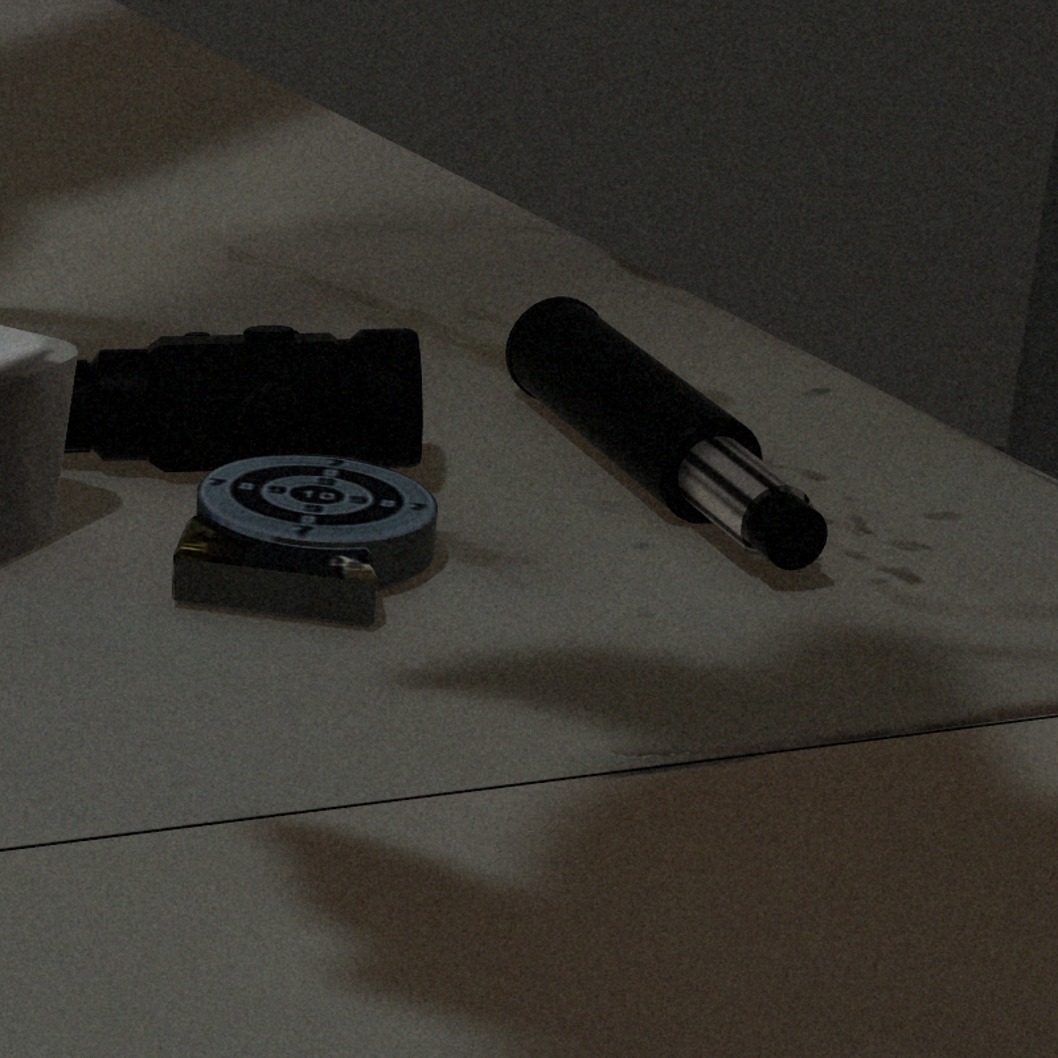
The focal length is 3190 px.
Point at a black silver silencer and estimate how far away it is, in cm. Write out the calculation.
Location: (650, 401)
Edge pixels: (634, 480), (702, 394)
Span in the image = √((702 − 634)² + (480 − 394)²) = 110 px
Physical span ≈ 2.2 cm
Distance from the camera = focal length × physical span / span in the image = 3190 × 2.2 / 110 = 63.8 cm
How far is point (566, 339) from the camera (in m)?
0.666
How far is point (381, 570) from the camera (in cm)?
57.1
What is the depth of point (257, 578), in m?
0.556
